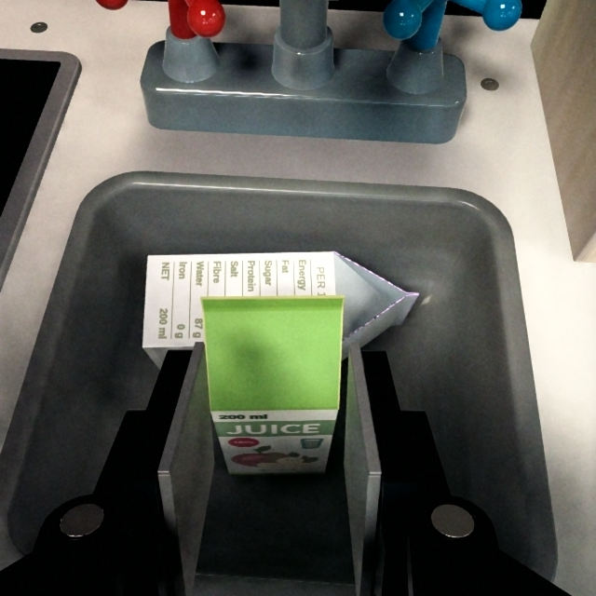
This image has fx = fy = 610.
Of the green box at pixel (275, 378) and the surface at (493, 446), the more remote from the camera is the surface at (493, 446).
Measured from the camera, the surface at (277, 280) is 23.2 centimetres away.
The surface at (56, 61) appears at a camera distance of 26.7 centimetres.
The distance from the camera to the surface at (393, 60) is 23.3 centimetres.
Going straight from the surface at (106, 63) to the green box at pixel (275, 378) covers 18.2 centimetres.
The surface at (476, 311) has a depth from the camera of 23.1 centimetres.
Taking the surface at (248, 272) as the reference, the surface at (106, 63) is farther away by 3.9 centimetres.
